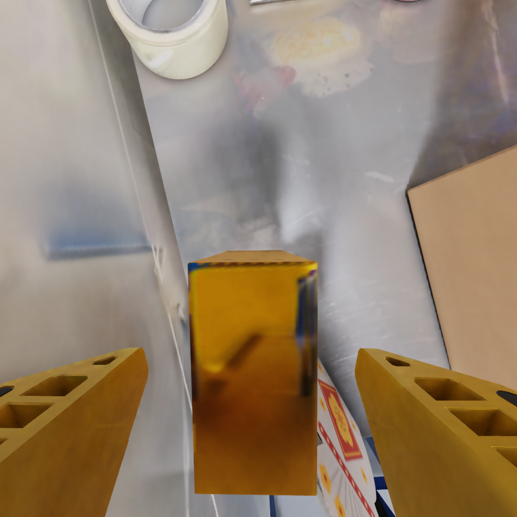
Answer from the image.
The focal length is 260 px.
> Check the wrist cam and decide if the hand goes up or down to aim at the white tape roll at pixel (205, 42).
Up.
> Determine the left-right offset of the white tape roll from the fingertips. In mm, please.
43 mm left.
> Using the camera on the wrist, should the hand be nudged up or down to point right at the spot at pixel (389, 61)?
Up.
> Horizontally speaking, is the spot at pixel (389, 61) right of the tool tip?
Yes.
